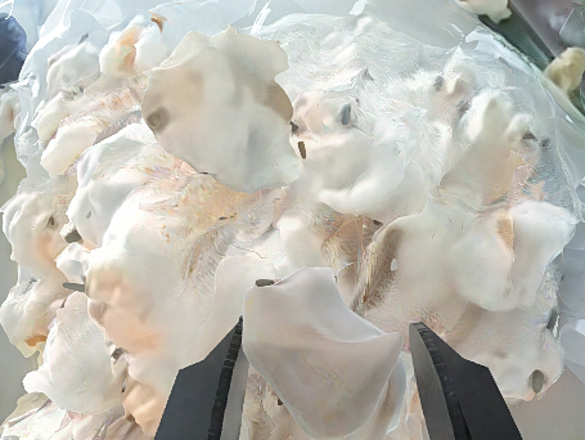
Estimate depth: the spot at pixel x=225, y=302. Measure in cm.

Approx. 16.5 centimetres.

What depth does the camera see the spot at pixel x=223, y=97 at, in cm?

Approx. 17.2 centimetres.

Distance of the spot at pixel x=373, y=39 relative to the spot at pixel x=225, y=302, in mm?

Approx. 222 millimetres.

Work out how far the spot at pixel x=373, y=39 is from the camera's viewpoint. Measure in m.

Approx. 0.299 metres.

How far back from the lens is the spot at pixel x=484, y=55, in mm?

Approx. 347 millimetres.

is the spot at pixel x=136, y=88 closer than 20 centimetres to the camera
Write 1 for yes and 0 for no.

0

